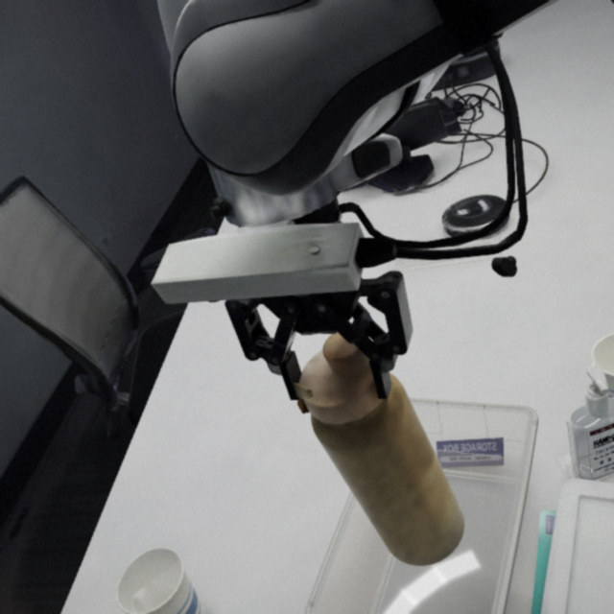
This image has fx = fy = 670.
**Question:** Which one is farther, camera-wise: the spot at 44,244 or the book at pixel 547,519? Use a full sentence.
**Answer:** Given the spot at 44,244 and the book at pixel 547,519, the farther one from the lens is the spot at 44,244.

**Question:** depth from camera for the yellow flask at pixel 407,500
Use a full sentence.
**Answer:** In camera coordinates, the yellow flask at pixel 407,500 has a depth of 0.607 m.

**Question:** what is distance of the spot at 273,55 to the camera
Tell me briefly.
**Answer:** The camera depth at the spot at 273,55 is 0.276 m.

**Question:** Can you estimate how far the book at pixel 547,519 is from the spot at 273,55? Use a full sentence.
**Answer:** The direct distance between the spot at 273,55 and the book at pixel 547,519 works out to 0.689 m.

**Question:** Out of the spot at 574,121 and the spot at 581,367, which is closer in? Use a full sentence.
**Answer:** Between the spot at 574,121 and the spot at 581,367, the one that comes first in depth is the spot at 581,367.

